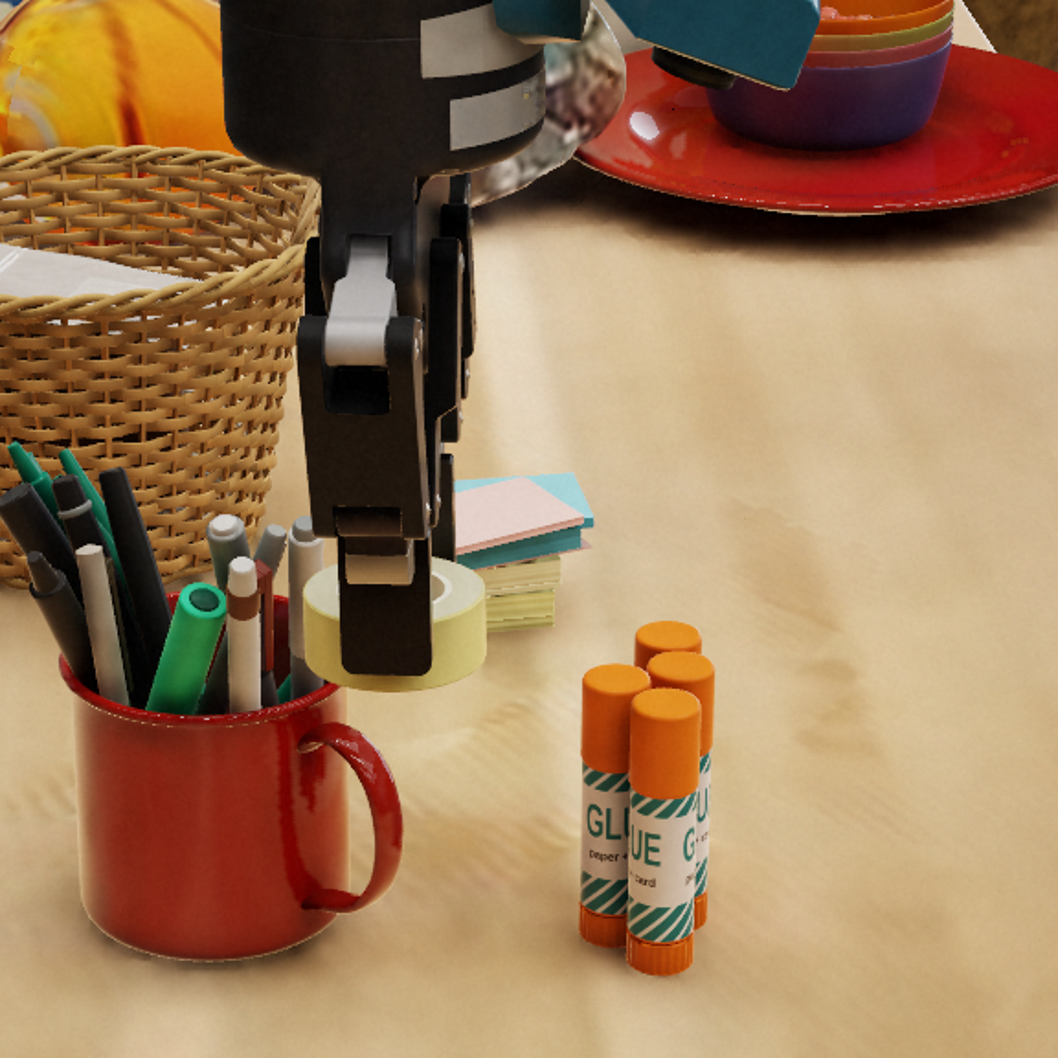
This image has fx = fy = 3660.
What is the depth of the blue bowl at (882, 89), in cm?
168.0
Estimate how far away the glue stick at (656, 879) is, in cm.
101.4
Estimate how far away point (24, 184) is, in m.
1.350
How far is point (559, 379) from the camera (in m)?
1.458
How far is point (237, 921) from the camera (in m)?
1.040
